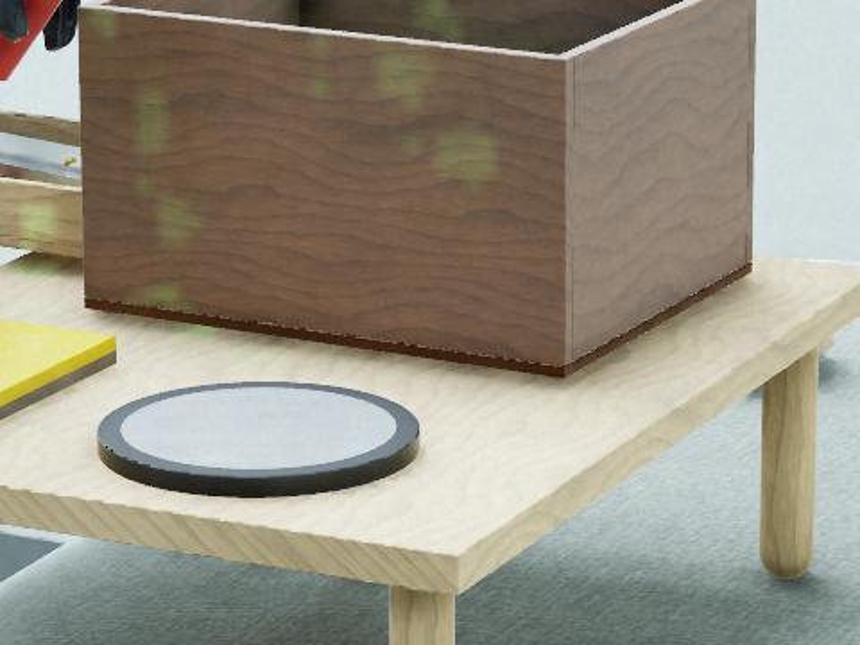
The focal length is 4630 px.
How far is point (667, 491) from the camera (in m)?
1.260
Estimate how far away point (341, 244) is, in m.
1.098
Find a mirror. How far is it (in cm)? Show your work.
Position in the image: (267, 432)
Opposite edges: (96, 439), (421, 439)
Size in the image = 421 - 96 = 325 px
True size: about 7.2 cm
Depth = focal length * true size / size in the image = 4630 * 7.2 / 325 = 102.6 cm
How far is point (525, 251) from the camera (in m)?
1.073
